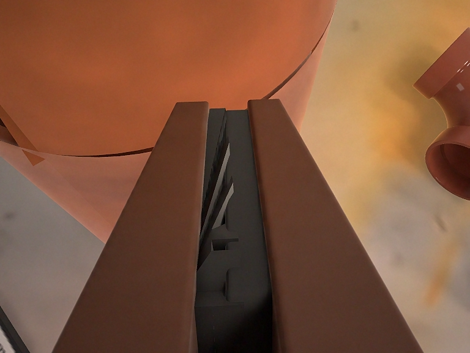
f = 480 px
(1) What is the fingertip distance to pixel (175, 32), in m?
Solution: 0.026 metres.
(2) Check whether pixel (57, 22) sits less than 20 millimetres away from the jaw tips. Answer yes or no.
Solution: No.
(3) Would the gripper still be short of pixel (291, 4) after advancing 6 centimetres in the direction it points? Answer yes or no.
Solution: No.
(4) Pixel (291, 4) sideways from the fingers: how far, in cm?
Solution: 1.1 centimetres to the right.
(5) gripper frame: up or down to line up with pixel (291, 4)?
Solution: Up.
